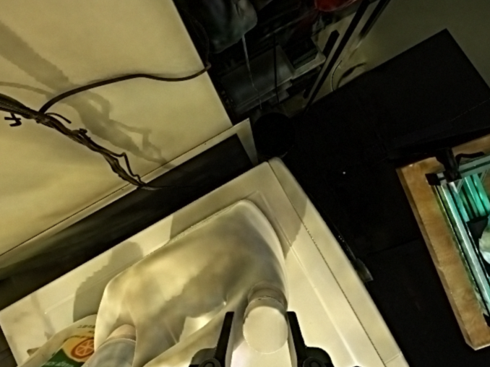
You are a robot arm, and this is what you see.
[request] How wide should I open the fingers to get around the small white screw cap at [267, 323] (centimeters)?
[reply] about 3.2 centimeters
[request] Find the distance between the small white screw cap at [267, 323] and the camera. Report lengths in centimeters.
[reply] about 13.0 centimeters
